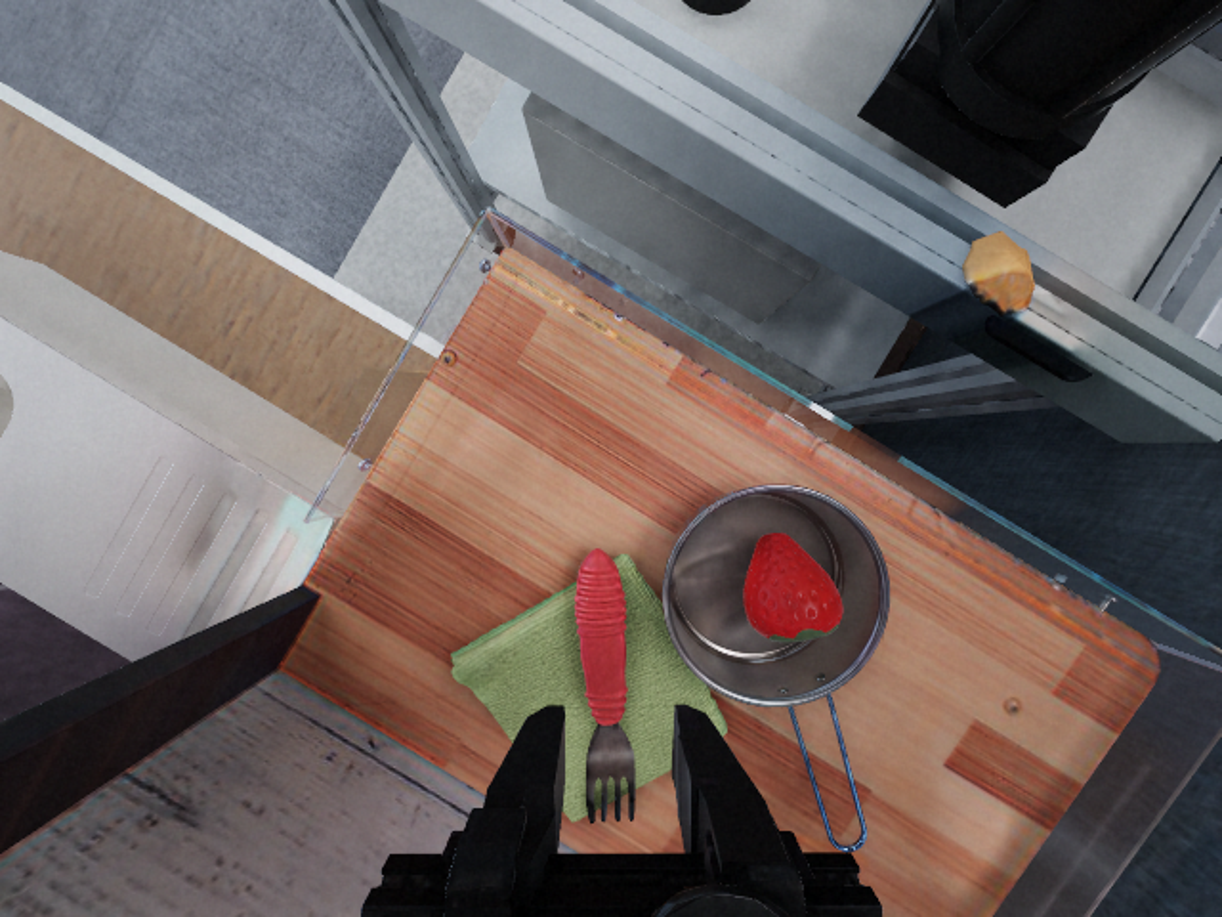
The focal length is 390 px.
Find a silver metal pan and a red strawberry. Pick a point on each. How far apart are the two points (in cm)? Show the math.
Silver metal pan: pixel (762, 675), depth ≈ 18.3 cm
Red strawberry: pixel (779, 600), depth ≈ 15.7 cm
Offset across the image ≈ 4.5 cm
Depth offset = 18.3 - 15.7 = 2.6 cm
Straight-line distance = sqrt(offset across the image^2 + depth offset^2) = sqrt(4.5^2 + 2.6^2) = 5.2 cm
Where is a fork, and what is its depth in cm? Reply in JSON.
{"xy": [598, 646], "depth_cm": 17.3}
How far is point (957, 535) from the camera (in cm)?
19.3
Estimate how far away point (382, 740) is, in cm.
19.5
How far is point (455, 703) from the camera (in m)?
0.20
